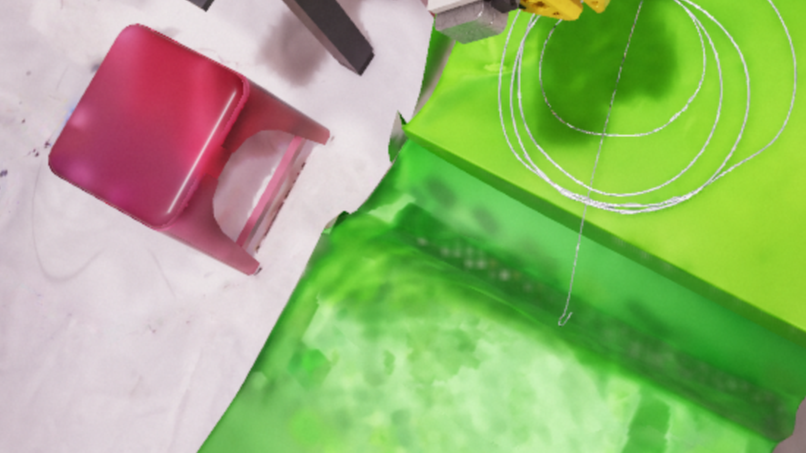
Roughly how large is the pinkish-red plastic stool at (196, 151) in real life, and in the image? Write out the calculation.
Physical size ≈ 29.2 cm
Edge pixels: (85, 90), (276, 195)
Apparent size = √((276 - 85)² + (195 - 90)²) = 218 px
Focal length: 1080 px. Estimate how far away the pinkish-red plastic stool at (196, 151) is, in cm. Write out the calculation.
Depth = focal length × physical size / apparent size = 1080 × 29.2 / 218 = 144.7 cm
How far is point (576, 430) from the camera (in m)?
0.93
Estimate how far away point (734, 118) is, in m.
0.98
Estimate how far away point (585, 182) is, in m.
0.99
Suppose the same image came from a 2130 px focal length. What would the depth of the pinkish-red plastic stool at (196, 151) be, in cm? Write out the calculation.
Depth = focal length × physical size / apparent size = 2130 × 29.2 / 218 = 285.3 cm
